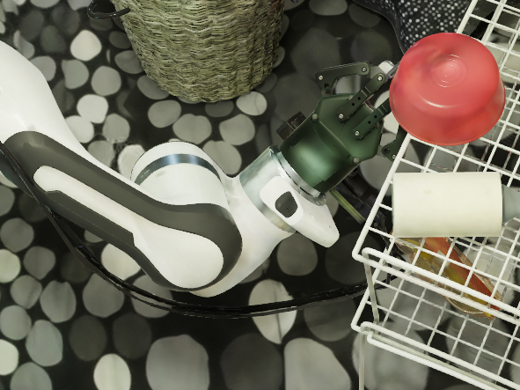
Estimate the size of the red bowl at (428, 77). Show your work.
Physical span ≈ 11.6 cm
Edge pixels: (390, 108), (499, 72)
Apparent span = √((499 − 390)² + (108 − 72)²) = 115 px
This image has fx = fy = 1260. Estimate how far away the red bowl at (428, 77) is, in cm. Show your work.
Depth = focal length × physical span ÷ apparent span = 1260 × 11.6 ÷ 115 = 127.1 cm
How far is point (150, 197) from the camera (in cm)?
121.6
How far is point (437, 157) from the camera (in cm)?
164.6
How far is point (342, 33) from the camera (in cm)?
172.7
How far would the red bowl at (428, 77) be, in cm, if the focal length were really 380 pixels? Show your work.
Depth = focal length × physical span ÷ apparent span = 380 × 11.6 ÷ 115 = 38.3 cm
